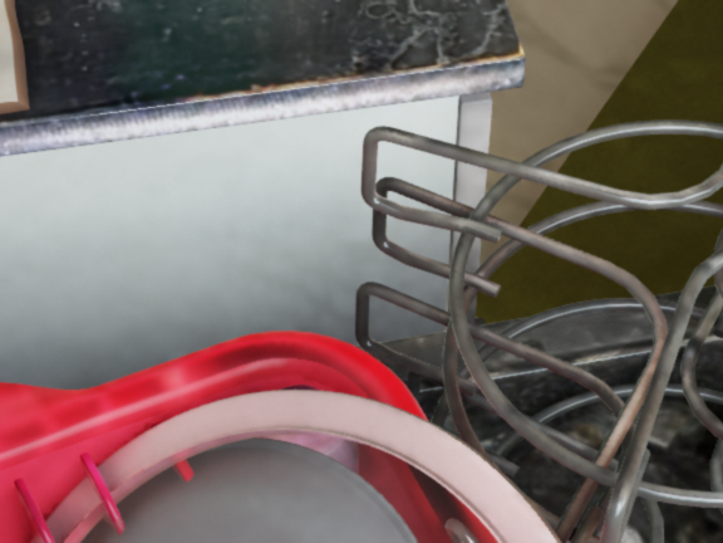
Could you check if the metal wire rack at x=629, y=411 is closer to the camera than 140cm?
A. No B. Yes
Answer:
B. Yes
I want to know how far the spot at x=23, y=52 is from the camera.
A. 56.9cm B. 94.1cm
Answer:
B. 94.1cm
Give me the range from the camera to the spot at x=54, y=532.
A. 64.3cm B. 30.6cm
Answer:
A. 64.3cm
